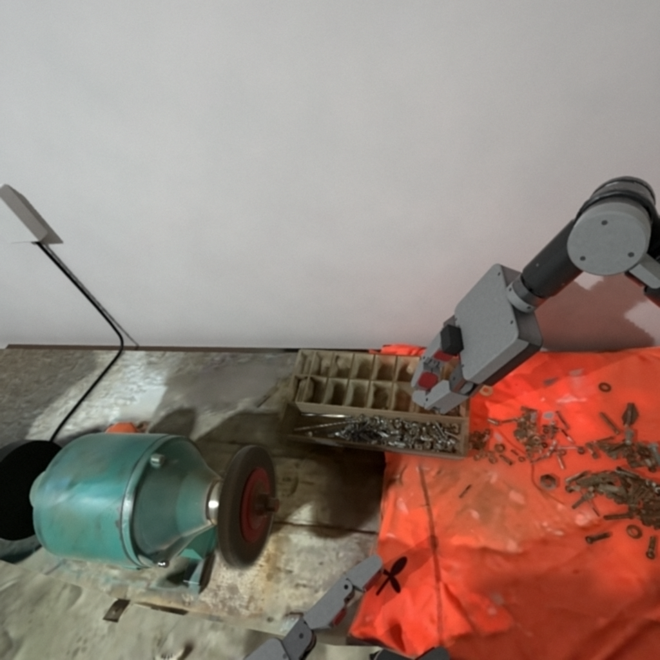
[INFO] Distance (the bench grinder wheel at x=241, y=485, the teal bench grinder at x=145, y=480) (centimetres): 12.8
[INFO] direct distance pixel x=454, y=134–pixel x=559, y=524 (centimetres): 58.7
[INFO] closer: pixel x=202, y=539 or the teal bench grinder at x=145, y=480: teal bench grinder at x=145, y=480
[INFO] front-most of pixel x=559, y=524, pixel x=400, y=283: pixel x=559, y=524
